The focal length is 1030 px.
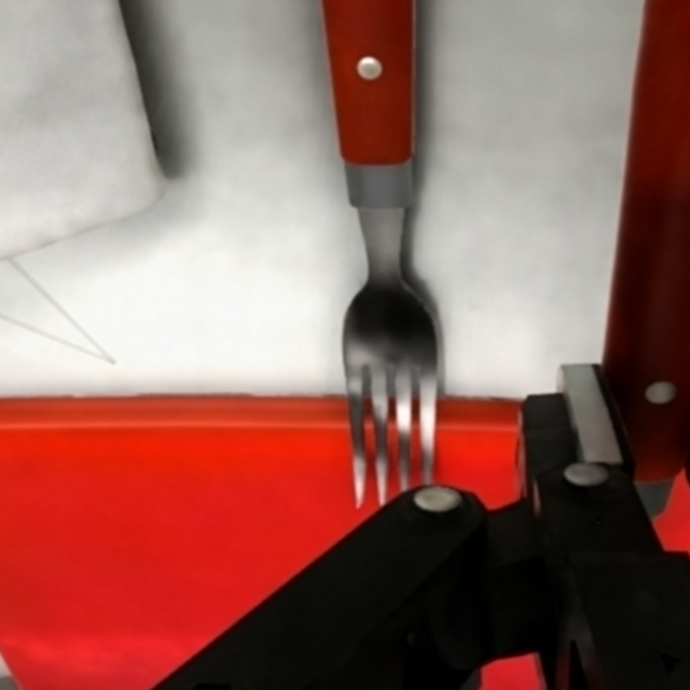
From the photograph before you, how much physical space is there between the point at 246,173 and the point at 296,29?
0.122ft

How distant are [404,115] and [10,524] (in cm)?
18.7

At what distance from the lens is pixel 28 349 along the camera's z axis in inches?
11.02

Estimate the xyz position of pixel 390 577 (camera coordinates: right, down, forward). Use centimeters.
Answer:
(0.5, 2.5, 10.7)

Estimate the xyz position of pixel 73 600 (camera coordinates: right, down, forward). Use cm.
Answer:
(-8.9, 8.5, 34.7)

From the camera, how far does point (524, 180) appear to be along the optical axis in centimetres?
22.8

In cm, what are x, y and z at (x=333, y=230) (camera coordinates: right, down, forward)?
(-0.2, -2.7, 24.3)

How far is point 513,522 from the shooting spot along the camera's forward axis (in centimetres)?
12.3

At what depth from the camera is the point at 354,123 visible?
20.9cm

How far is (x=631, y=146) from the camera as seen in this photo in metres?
0.127

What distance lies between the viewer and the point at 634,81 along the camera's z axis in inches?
4.83

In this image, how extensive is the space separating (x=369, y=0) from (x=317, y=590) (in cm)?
12.4

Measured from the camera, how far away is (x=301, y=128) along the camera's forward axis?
22.5cm

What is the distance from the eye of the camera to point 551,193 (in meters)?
0.230

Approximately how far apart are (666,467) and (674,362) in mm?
24

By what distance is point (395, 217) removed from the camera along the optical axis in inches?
8.99

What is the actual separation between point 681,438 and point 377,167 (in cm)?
9.1
